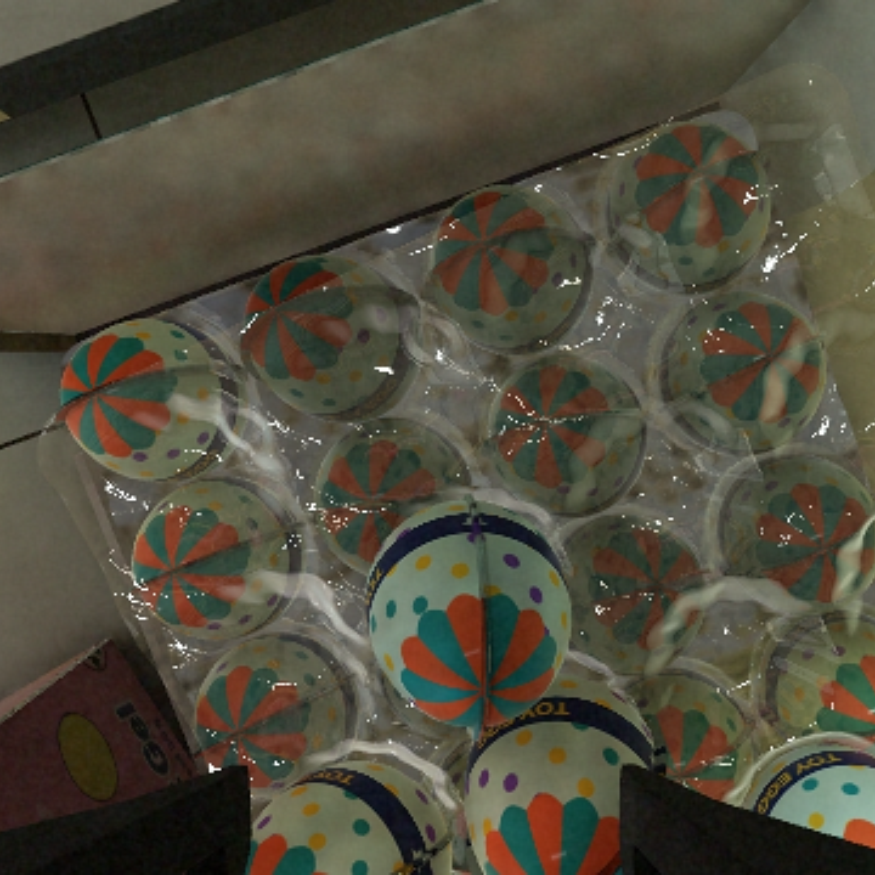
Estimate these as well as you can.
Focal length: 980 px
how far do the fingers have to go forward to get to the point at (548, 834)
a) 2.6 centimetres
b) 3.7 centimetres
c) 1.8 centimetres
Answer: b
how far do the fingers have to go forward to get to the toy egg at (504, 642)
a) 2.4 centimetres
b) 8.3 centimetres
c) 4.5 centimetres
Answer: c
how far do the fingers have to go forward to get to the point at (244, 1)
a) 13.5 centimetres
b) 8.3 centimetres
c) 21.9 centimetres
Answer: a
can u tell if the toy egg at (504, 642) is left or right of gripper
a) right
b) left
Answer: a
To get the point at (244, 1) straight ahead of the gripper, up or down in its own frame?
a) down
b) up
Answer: b
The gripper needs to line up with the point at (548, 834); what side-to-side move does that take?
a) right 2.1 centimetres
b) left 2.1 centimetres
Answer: a
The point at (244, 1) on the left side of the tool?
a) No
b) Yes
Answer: b
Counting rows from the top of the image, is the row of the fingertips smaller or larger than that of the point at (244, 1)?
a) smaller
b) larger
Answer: b
